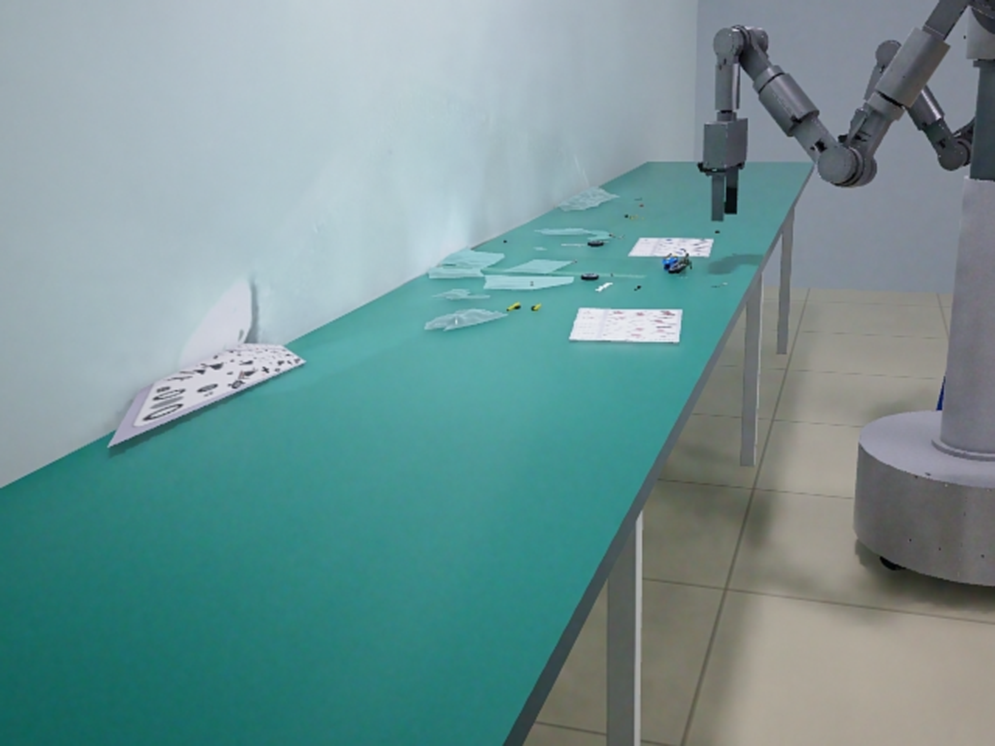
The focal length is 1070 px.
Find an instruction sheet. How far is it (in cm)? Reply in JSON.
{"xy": [251, 361], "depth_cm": 149.4}
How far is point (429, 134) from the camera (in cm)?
214.4
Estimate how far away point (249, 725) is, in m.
0.705
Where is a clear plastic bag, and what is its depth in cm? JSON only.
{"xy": [448, 319], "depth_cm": 174.0}
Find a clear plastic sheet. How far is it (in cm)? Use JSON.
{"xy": [538, 282], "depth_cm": 204.9}
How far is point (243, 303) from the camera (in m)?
1.535
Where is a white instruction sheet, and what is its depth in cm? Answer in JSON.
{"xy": [687, 244], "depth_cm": 239.8}
